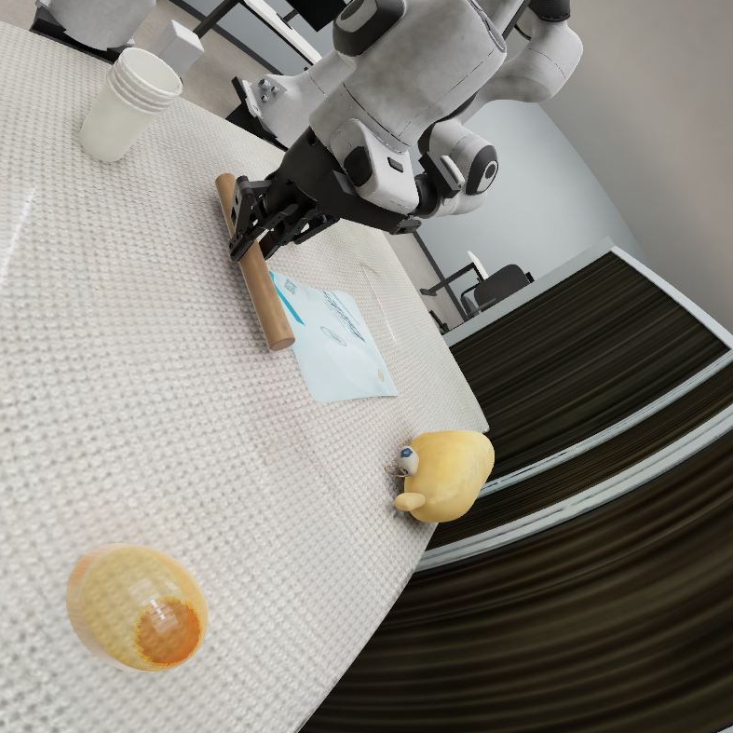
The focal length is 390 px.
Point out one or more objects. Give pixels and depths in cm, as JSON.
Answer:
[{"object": "light blue packaging bag", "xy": [349, 372], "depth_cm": 51.2}, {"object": "orange translucent dome", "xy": [115, 629], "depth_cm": 12.8}, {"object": "yellow plush toy", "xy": [447, 482], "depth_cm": 43.8}, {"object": "brown wooden rolling pin", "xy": [259, 295], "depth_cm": 38.9}]

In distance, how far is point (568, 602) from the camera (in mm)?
330

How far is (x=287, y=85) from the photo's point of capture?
2.160 feet

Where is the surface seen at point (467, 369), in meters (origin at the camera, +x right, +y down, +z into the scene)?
(0.381, 0.014, 1.456)

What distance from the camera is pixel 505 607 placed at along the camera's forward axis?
1.258ft

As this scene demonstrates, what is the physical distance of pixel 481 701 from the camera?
0.267 meters

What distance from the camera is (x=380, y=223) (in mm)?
333

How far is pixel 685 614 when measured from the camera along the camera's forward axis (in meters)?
0.212

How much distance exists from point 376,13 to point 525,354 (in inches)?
47.54

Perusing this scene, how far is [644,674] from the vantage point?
0.624 ft

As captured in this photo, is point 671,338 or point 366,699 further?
point 671,338

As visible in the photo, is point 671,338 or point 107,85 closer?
point 107,85

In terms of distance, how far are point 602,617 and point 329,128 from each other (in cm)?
51.1

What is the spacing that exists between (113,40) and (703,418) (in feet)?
3.373

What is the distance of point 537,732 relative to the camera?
0.201 meters

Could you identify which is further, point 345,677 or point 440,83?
point 345,677

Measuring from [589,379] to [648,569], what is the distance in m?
0.801

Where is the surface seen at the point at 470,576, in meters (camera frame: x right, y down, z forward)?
(0.140, 0.296, 0.481)
